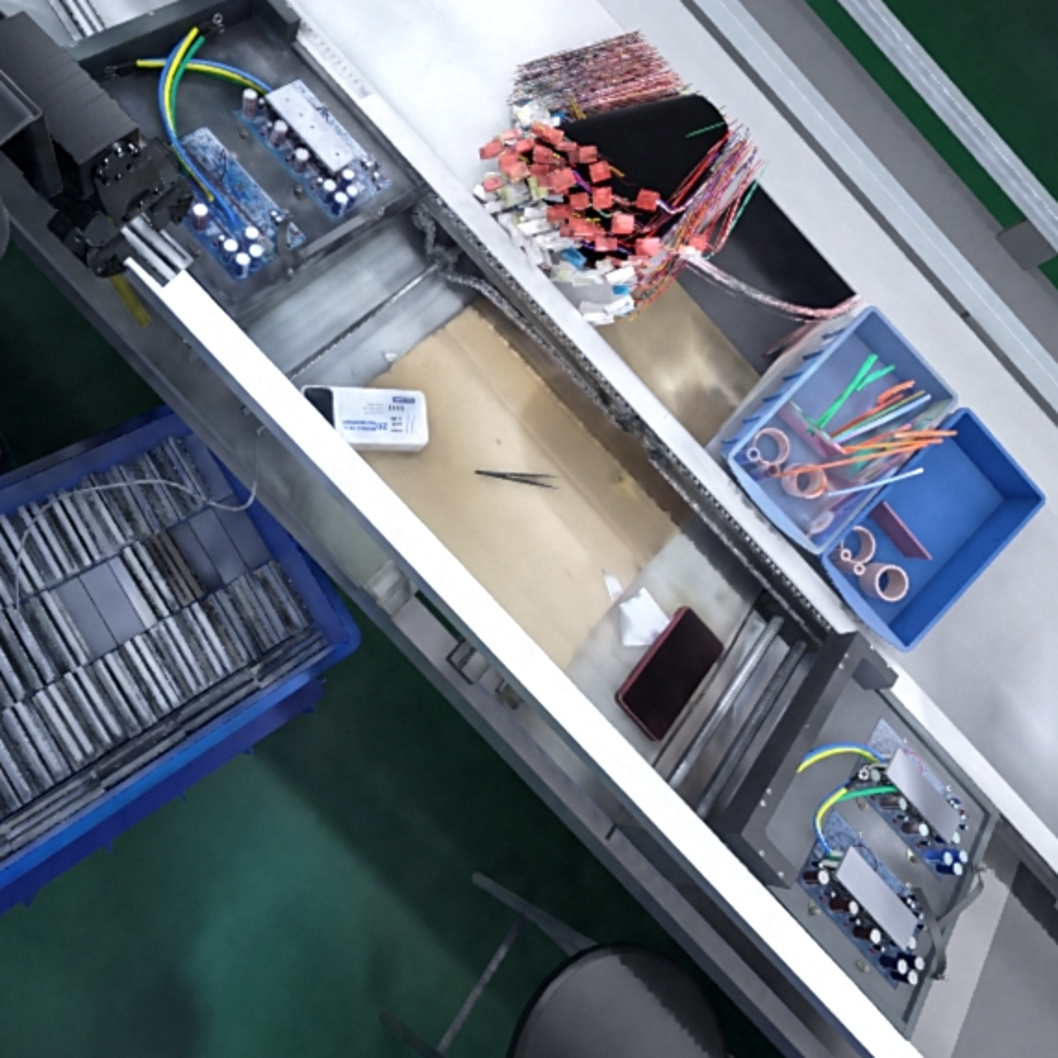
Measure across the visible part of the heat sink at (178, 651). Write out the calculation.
Real span ≈ 11.1 cm
Opposite edges: (162, 622), (201, 690)
Span in pixels = √((201 - 162)² + (690 - 622)²) = 78 px
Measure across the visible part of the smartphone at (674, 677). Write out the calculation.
Real span ≈ 8.2 cm
Opposite edges: (644, 654), (694, 692)
Span in pixels = √((694 - 644)² + (692 - 654)²) = 63 px
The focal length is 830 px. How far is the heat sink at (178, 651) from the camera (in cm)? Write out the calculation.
Depth = focal length × real span / span in pixels = 830 × 11.1 / 78 = 118.1 cm
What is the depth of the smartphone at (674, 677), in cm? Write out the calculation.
Depth = focal length × real span / span in pixels = 830 × 8.2 / 63 = 108.0 cm
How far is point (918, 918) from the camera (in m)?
0.933
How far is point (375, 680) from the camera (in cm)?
151.9
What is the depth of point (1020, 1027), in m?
1.084
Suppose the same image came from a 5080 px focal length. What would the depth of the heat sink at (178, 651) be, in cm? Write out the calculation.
Depth = focal length × real span / span in pixels = 5080 × 11.1 / 78 = 722.9 cm
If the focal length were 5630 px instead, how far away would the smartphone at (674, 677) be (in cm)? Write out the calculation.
Depth = focal length × real span / span in pixels = 5630 × 8.2 / 63 = 732.8 cm
